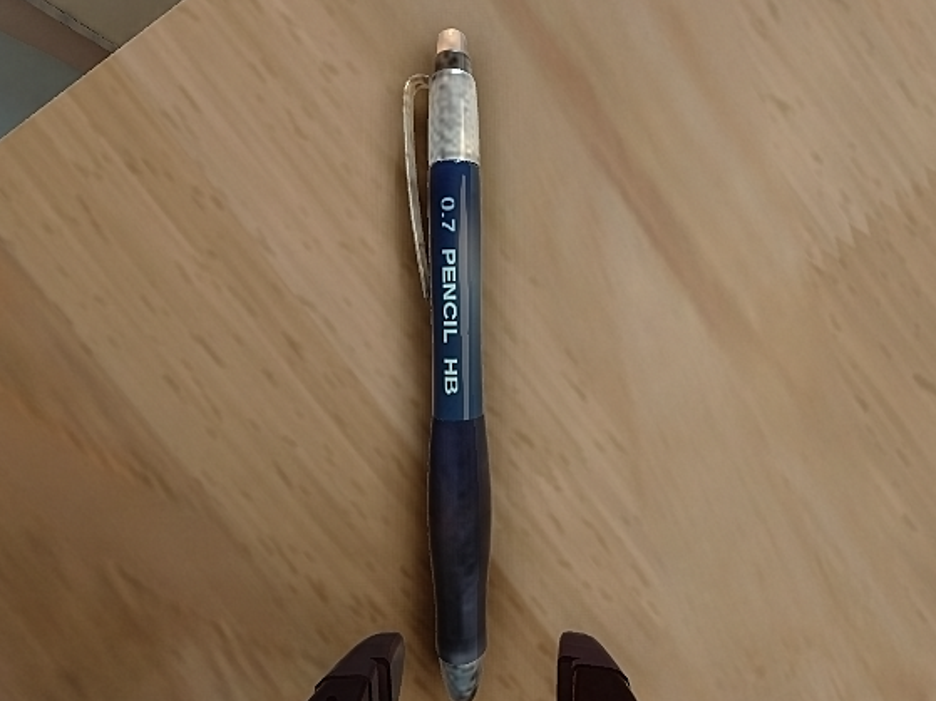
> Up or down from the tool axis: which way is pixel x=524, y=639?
down
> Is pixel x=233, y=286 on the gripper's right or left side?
left
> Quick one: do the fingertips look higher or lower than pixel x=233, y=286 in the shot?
lower
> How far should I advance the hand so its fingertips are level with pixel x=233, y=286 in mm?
~17 mm
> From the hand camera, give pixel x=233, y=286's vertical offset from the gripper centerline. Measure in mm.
up: 66 mm
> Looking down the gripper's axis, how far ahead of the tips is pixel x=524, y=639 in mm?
~14 mm
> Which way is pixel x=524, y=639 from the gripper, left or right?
right
